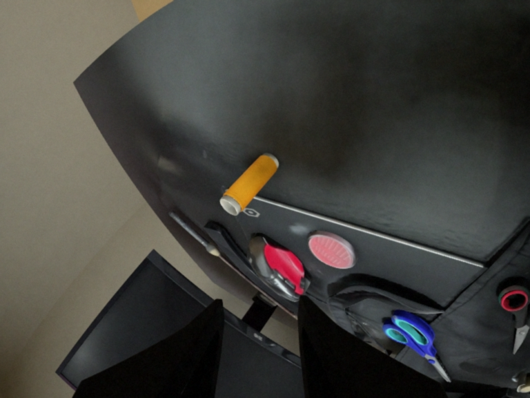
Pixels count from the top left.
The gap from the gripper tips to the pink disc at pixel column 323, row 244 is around 0.134 m.
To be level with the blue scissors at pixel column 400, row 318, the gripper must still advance 0.095 m.
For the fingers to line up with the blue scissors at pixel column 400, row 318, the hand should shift 0.163 m right.
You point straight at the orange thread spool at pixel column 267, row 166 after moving 0.003 m right and 0.046 m up.
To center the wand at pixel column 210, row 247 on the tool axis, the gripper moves 0.106 m left and 0.148 m down.
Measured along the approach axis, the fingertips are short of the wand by 0.316 m.
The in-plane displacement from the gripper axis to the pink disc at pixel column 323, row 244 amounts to 0.057 m right and 0.031 m down.
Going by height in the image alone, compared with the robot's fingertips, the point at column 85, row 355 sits lower.
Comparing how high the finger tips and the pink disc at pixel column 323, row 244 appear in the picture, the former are lower.
